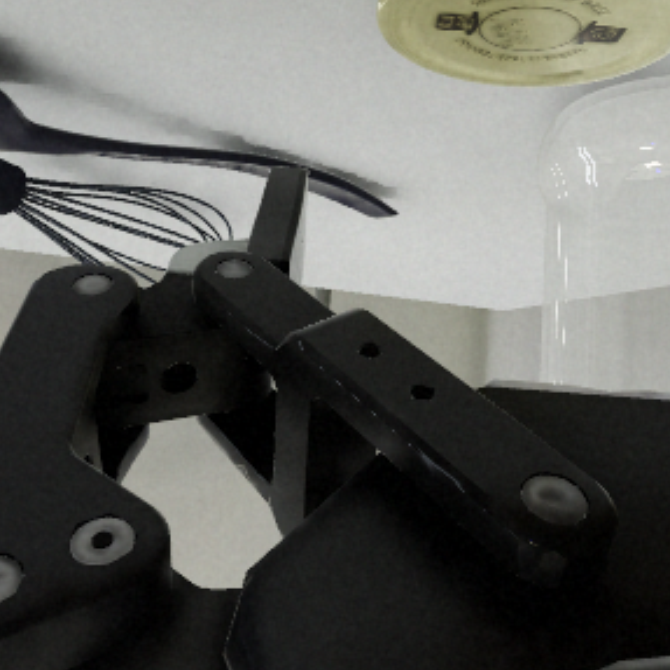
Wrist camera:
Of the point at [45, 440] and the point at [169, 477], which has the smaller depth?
point at [45, 440]
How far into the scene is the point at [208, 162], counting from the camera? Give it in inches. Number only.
11.8
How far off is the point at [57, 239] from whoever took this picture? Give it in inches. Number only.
14.0
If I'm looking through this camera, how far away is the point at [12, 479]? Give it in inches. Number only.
3.3
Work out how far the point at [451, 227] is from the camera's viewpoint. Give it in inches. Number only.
16.5
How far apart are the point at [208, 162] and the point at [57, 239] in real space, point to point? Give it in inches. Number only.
3.7
